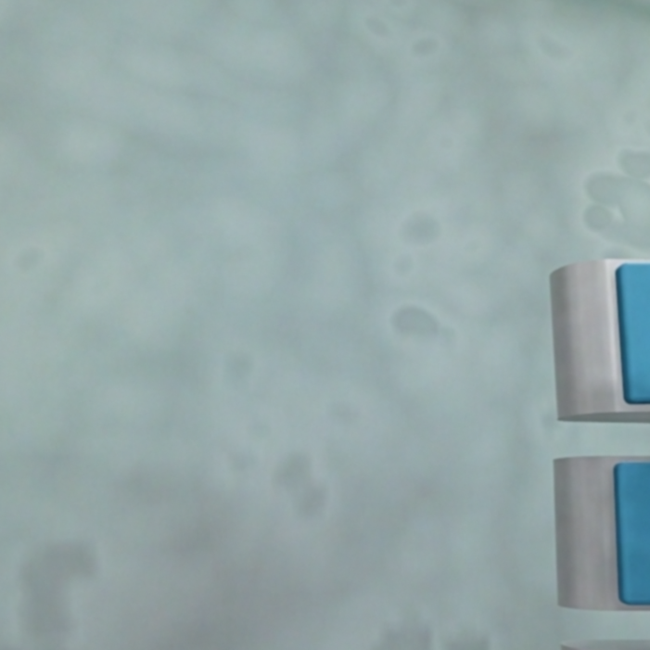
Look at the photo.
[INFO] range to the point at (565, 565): 12 centimeters.
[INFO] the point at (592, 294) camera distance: 12 centimeters.
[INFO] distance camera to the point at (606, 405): 11 centimeters.
